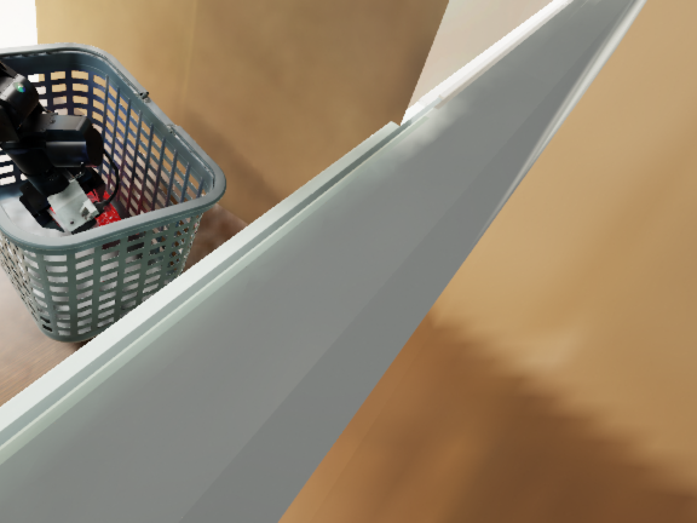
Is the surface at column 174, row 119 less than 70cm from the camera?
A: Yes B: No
B: No
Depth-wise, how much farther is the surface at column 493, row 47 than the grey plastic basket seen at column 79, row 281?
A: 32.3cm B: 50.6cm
B: 50.6cm
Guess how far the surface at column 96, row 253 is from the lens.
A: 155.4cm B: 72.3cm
B: 72.3cm
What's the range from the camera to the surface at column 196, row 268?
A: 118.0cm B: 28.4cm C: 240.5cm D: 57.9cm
D: 57.9cm
